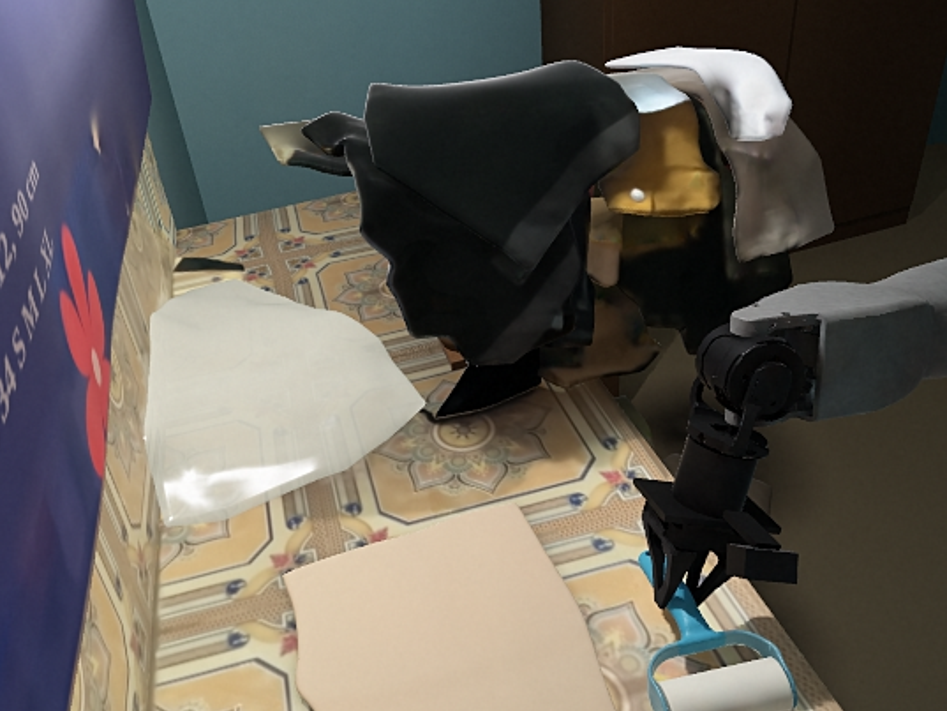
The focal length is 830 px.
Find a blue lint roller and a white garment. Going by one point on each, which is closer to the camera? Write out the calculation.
Blue lint roller: pixel (743, 687), depth: about 63.3 cm
White garment: pixel (764, 115), depth: about 84.5 cm
Depths: 63.3 < 84.5
Answer: blue lint roller
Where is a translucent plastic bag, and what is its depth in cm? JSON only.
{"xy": [253, 383], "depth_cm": 109.1}
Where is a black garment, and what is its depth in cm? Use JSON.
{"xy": [480, 168], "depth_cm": 84.4}
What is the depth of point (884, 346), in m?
0.654
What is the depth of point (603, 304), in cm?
107.7
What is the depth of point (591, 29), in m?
2.202
